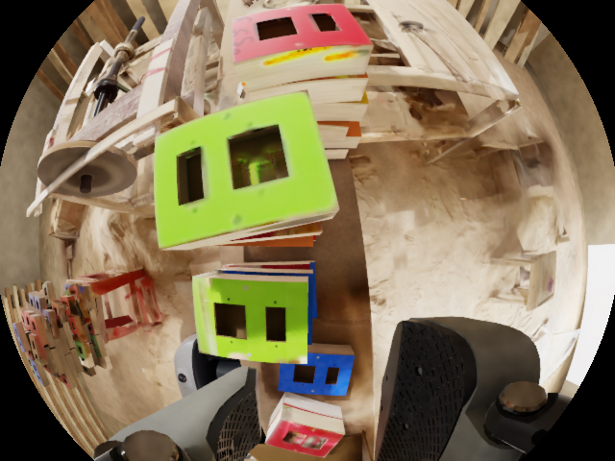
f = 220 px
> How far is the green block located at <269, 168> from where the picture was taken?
approximately 150 millimetres
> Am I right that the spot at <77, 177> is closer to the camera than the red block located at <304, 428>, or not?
no
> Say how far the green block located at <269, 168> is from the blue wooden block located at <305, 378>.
approximately 345 millimetres
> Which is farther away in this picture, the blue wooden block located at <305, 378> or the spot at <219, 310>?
the blue wooden block located at <305, 378>
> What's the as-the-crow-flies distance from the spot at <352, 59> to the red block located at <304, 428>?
approximately 468 millimetres
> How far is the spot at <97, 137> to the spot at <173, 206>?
approximately 460 millimetres
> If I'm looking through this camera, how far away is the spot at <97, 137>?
approximately 284 millimetres
